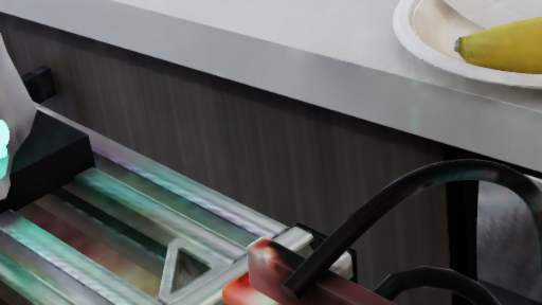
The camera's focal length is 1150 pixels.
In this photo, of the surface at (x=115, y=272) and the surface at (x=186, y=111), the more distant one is the surface at (x=186, y=111).
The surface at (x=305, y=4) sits 0.85 meters from the camera.
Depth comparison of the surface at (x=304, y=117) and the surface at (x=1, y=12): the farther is the surface at (x=1, y=12).
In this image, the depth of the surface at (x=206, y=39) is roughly 0.85 meters.
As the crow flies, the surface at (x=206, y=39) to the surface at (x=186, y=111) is 0.10 meters.
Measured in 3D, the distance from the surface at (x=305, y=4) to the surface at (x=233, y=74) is 0.07 meters.
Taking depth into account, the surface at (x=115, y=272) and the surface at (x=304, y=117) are 0.28 meters apart.
